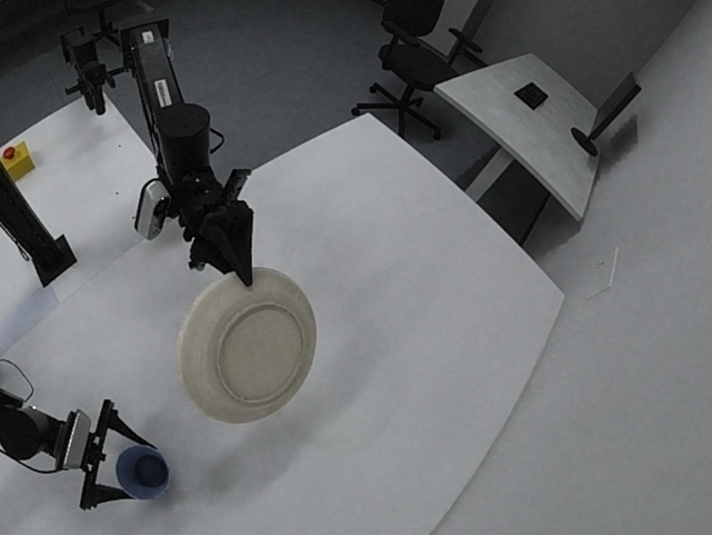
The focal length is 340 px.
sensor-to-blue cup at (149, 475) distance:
402 millimeters.
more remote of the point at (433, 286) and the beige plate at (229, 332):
The point at (433, 286).
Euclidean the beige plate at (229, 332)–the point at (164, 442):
304 millimeters.
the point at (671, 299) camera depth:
425 millimeters.
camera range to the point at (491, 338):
726 millimeters.
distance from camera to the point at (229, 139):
1741 millimeters.
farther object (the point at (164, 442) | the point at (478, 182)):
The point at (478, 182).
